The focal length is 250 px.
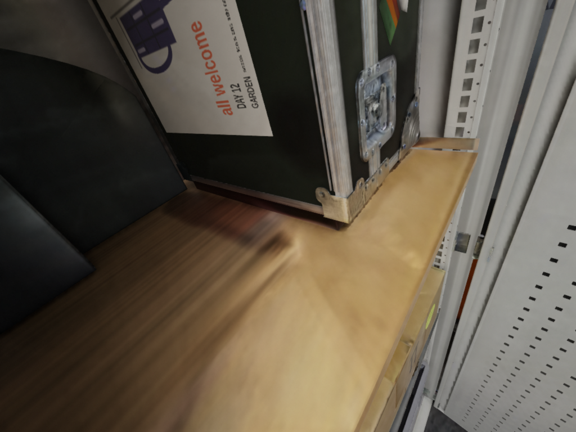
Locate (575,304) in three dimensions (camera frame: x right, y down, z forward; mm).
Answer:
(527, 162, 452)

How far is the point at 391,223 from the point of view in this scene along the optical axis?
0.336m

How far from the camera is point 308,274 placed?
0.986ft

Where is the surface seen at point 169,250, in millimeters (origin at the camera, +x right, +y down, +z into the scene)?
(-199, 57, 413)

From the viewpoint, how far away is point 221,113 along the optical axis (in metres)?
0.349

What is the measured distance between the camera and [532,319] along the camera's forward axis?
1.731 ft

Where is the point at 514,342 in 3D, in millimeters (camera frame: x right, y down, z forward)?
(545, 304, 592)

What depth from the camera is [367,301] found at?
0.835 ft

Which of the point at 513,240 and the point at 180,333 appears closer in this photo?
the point at 180,333

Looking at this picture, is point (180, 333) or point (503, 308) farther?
point (503, 308)

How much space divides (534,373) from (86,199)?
1.064 meters

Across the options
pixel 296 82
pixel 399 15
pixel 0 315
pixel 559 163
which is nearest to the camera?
pixel 296 82

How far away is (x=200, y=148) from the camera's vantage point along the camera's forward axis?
1.467 feet

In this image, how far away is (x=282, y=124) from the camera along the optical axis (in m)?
0.289

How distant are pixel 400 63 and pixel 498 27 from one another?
136mm

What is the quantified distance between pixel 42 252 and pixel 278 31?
43.4cm

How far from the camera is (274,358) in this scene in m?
0.232

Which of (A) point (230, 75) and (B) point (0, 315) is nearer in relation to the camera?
(A) point (230, 75)

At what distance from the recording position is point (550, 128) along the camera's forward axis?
360 millimetres

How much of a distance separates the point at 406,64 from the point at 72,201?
587 mm

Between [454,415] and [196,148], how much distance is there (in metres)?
1.357

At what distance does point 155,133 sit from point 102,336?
1.271 feet

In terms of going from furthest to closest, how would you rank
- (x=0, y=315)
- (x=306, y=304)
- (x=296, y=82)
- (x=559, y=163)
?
(x=559, y=163) > (x=0, y=315) > (x=306, y=304) > (x=296, y=82)
